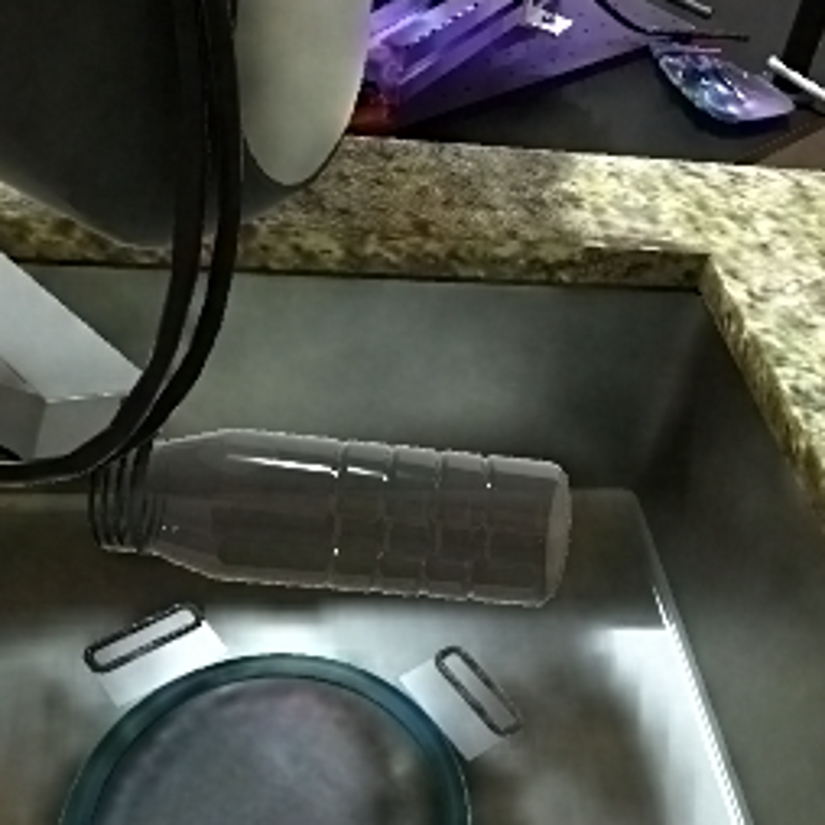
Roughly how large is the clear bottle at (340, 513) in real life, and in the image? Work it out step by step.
Actual size ≈ 20.4 cm
Endpoints: (88, 492), (568, 532)
Size in pixels = √((568 − 88)² + (532 − 492)²) = 482 px
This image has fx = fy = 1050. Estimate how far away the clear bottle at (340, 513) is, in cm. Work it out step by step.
Depth = focal length × actual size / size in pixels = 1050 × 20.4 / 482 = 44.4 cm
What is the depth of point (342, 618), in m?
0.484
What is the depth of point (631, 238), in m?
0.471
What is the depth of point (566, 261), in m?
0.461
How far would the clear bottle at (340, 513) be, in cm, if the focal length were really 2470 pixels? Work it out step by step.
Depth = focal length × actual size / size in pixels = 2470 × 20.4 / 482 = 104.5 cm
